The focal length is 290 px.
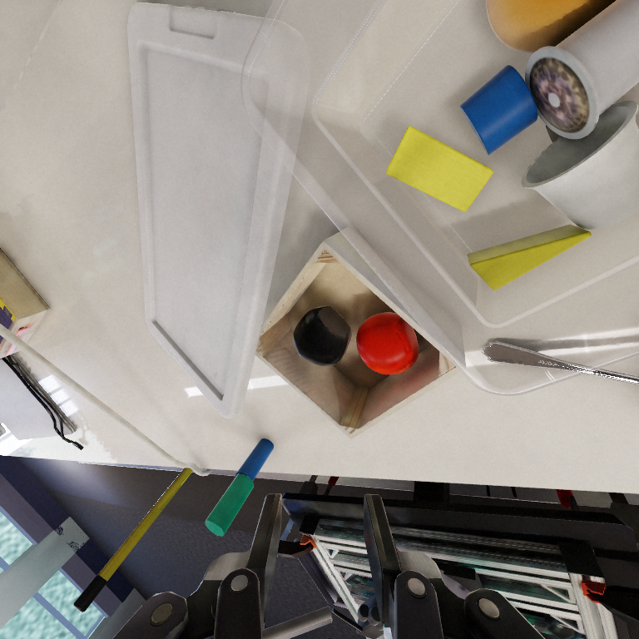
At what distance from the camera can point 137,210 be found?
1.107 feet

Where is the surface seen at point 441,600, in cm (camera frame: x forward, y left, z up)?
(8.5, -3.6, -8.3)

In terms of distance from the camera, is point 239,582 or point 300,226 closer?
point 239,582

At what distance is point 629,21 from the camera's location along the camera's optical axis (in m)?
0.124

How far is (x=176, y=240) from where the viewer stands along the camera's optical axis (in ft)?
0.966

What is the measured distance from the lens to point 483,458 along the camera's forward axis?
0.303 m

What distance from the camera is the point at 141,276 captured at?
38.4 cm

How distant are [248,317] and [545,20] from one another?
0.251m

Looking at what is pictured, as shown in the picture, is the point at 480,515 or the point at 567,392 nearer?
the point at 567,392

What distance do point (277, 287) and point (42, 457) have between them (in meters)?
1.195

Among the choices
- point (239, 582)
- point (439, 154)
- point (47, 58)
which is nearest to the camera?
point (239, 582)

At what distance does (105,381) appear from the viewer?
0.554m

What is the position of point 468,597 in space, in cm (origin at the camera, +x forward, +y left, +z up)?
(8.1, -4.2, -7.8)

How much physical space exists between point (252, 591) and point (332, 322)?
0.184 metres

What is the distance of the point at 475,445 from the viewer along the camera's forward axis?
0.985 feet

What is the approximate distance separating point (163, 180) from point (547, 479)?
47.7 cm

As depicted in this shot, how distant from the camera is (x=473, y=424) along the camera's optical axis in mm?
291
